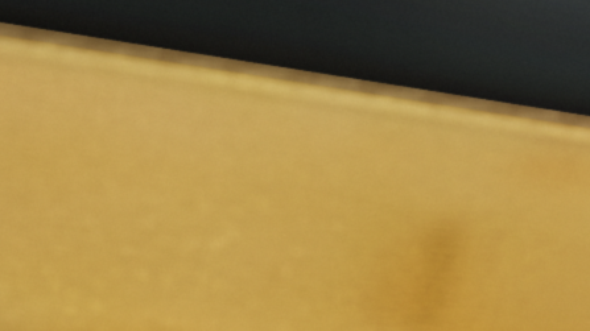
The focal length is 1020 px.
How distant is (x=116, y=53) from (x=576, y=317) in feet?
0.304

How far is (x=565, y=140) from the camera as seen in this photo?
17.0cm

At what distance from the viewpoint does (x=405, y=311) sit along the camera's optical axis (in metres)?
0.180

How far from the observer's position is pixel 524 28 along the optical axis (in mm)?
174

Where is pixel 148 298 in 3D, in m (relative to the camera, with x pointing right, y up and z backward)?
(-0.025, -0.023, -0.178)

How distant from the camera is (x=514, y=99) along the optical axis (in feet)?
0.584

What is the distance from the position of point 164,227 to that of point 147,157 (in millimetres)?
13

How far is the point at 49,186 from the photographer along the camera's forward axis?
0.558 feet

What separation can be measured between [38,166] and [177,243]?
26 millimetres

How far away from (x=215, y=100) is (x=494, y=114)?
0.046 m

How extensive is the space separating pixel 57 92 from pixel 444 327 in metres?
0.078

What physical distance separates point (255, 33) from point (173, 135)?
0.073 feet

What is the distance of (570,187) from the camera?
0.568ft

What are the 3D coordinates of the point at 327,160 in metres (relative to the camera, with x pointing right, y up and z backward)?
(0.006, 0.001, -0.170)

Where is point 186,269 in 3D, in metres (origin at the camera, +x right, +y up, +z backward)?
(-0.019, -0.018, -0.176)

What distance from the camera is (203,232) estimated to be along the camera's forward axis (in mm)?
174

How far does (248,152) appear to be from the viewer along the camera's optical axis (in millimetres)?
169

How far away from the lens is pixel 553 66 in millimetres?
176
